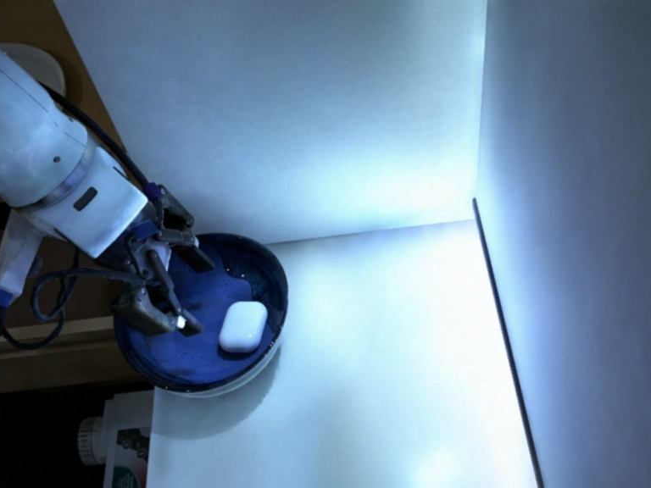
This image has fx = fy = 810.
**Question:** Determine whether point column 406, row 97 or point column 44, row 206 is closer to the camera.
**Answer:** point column 44, row 206

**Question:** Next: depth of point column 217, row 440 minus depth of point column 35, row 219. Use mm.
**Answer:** 156

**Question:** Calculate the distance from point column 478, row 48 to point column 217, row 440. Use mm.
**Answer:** 453

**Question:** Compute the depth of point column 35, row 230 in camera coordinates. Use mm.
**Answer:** 710

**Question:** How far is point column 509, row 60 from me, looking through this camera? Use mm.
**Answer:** 608

